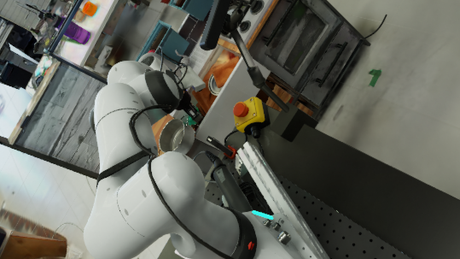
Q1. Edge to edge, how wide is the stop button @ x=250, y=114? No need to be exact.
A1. 0.1 m

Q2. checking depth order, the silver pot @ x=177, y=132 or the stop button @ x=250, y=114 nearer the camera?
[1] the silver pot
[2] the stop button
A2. 2

